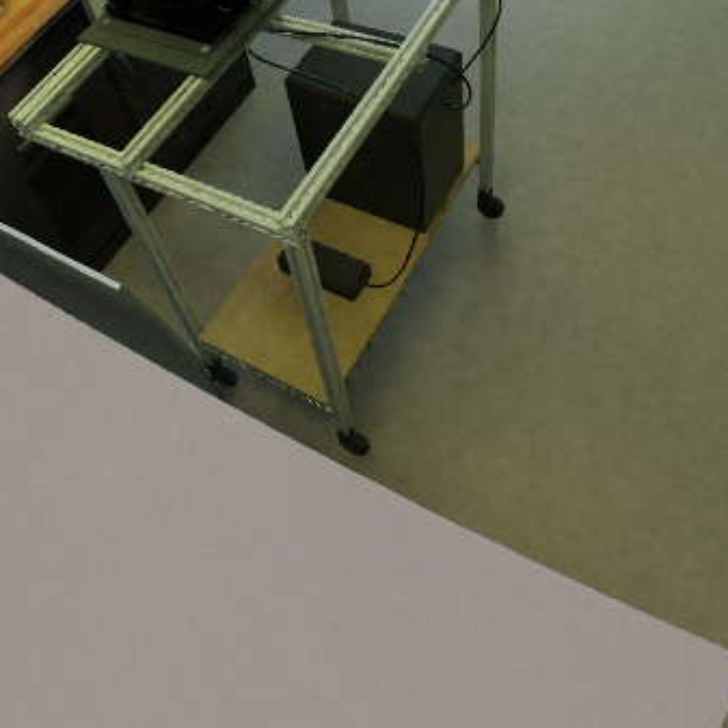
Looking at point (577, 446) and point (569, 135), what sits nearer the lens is point (577, 446).
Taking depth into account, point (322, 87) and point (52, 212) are 0.56 meters apart.
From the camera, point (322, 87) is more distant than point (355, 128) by 0.27 meters.
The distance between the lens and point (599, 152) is 1.48 meters.
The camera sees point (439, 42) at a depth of 1.68 meters.
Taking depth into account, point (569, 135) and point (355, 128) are 0.89 meters apart.
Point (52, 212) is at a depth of 1.26 meters.
